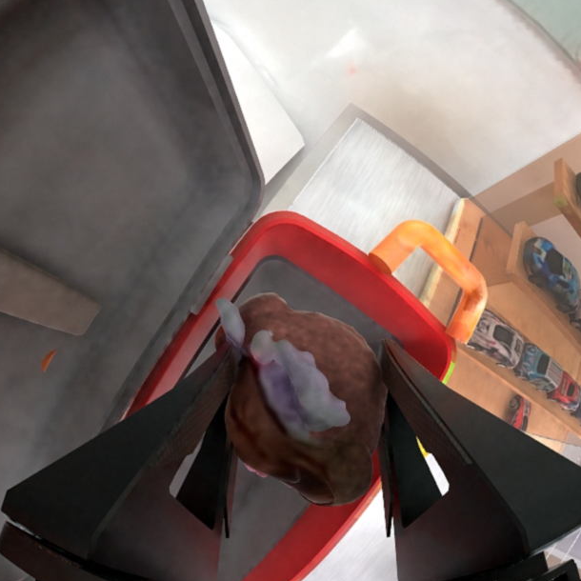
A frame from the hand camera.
How far does point (256, 481) lie from the point of view of this shot in cm? No need to be exact. Answer: 19
How far does point (160, 562) lie from the point of view of this shot in cm? No need to be exact. Answer: 4
How far does point (241, 329) lie from the point of view of this shot in cm? No need to be exact. Answer: 8
How far does the brown toy located at (336, 401) lie from the point of view of this shot in cm? No need to be exact. Answer: 7
How far does point (111, 312) lie from the point of view of this shot in cm? No need to be exact. Answer: 10
How far does point (257, 335) lie from the point of view of this shot in cm? No need to be exact. Answer: 8
Now find how far the brown toy located at (336, 401) is from point (160, 562). Use cm. No need to be exact. Answer: 5
